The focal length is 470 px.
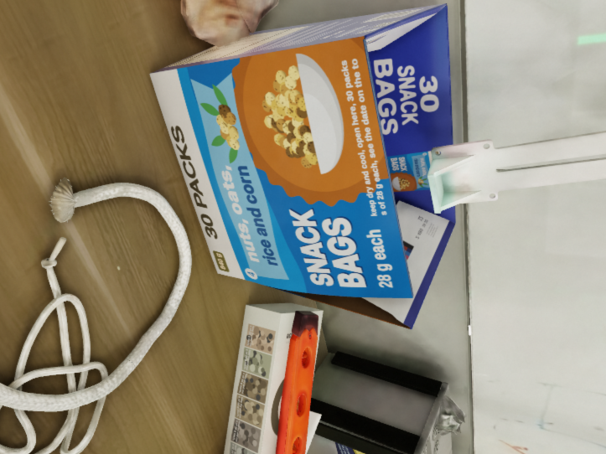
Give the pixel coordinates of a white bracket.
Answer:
[456,171]

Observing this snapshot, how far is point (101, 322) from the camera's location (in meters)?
0.42

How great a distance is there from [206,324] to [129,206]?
0.18 meters

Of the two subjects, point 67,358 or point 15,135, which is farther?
point 67,358

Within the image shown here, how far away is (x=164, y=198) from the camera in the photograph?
47.4cm

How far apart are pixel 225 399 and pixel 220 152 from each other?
0.33 m

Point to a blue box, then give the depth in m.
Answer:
(287, 214), 0.440 m

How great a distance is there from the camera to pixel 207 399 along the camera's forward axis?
0.56 m

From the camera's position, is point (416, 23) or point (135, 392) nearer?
point (416, 23)

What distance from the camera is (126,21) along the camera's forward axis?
417 mm

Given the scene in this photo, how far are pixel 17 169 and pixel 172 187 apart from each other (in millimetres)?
161

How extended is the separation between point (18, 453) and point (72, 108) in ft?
0.93

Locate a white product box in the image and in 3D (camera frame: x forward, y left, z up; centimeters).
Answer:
(256, 424), at (57.9, 5.9, -24.8)

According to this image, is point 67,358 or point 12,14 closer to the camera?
point 12,14

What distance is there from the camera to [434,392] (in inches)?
27.71

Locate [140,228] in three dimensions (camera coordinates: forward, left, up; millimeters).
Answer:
(451, 161, -1)

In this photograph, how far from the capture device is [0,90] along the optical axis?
0.33 m

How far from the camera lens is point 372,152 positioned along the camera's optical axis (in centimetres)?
37.0

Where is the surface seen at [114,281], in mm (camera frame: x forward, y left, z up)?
(430, 180, -51)

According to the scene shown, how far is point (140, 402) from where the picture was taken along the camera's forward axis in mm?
471
